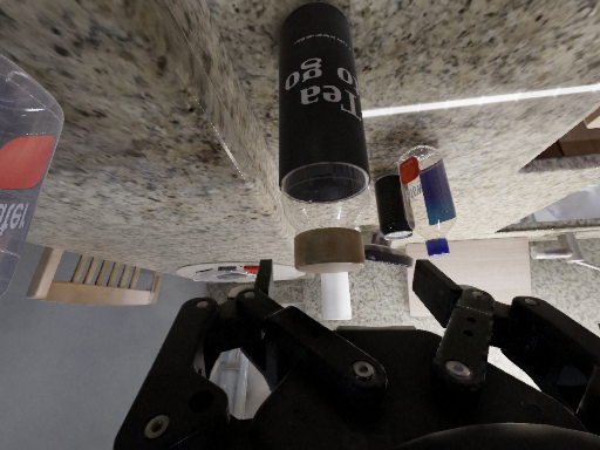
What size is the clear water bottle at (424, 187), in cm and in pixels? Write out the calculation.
Actual size ≈ 15.3 cm
Edges: (414, 147), (437, 238)
Apparent size = √((437 − 414)² + (238 − 147)²) = 94 px
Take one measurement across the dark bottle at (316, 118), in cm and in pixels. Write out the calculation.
Actual size ≈ 6.5 cm
Edges: (278, 118), (362, 118)
Apparent size = 362 − 278 = 84 px
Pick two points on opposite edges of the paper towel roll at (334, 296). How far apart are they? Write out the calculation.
Actual size ≈ 10.0 cm
Edges: (322, 297), (349, 295)
Apparent size = √((349 − 322)² + (297 − 295)²) = 27 px
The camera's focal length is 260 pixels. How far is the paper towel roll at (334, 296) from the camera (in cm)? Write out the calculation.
Distance = focal length × actual size ÷ apparent size = 260 × 10.0 ÷ 27 = 96.3 cm
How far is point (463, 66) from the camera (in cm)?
29.0
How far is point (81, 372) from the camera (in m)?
1.165
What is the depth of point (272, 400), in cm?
6.7
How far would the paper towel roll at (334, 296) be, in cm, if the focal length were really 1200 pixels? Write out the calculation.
Distance = focal length × actual size ÷ apparent size = 1200 × 10.0 ÷ 27 = 444.4 cm
